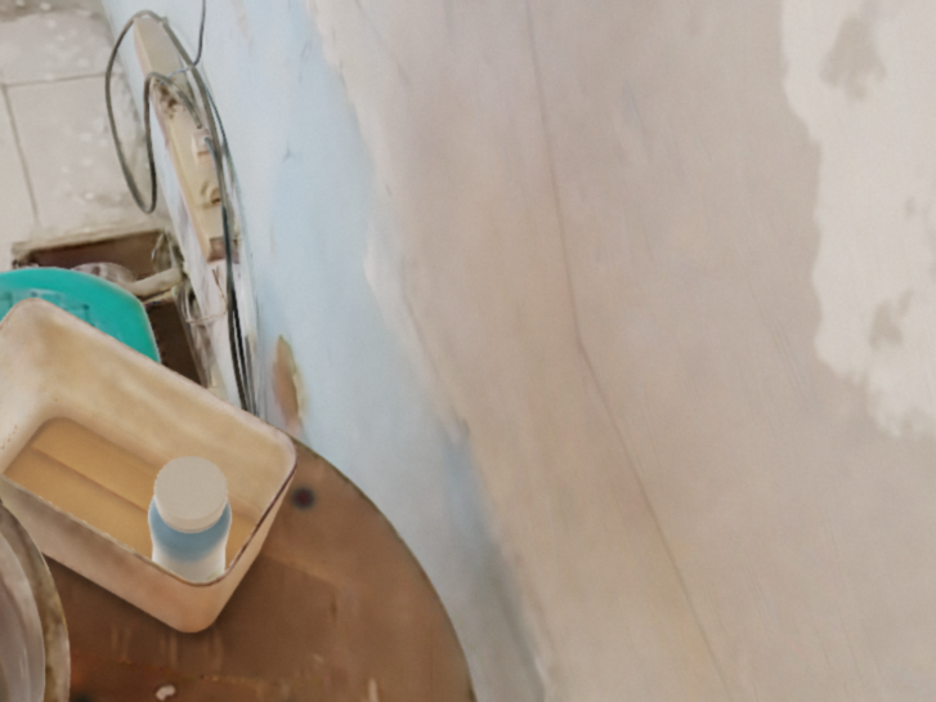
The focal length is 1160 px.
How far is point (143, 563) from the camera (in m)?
0.665
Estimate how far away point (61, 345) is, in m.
0.746
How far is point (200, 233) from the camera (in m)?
1.408
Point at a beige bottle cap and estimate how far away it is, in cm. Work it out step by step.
Pixel: (177, 488)
Endpoints: (191, 455), (191, 529)
Span in the image = 529 - 455 = 74 px
True span ~ 4.3 cm
Distance = focal length * true span / span in the image = 1160 * 4.3 / 74 = 67.4 cm
